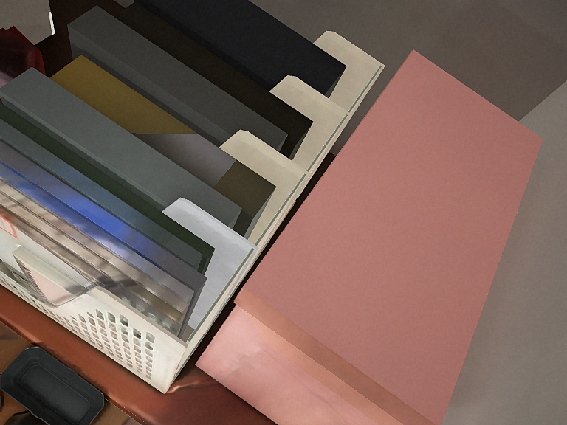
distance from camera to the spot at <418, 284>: 33.5 centimetres
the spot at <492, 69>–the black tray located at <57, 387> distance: 66.4 centimetres
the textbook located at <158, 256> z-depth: 34.0 centimetres
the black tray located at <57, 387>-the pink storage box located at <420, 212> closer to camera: the pink storage box
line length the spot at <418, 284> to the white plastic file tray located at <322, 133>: 17.9 centimetres
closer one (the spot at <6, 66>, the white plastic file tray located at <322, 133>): the white plastic file tray located at <322, 133>
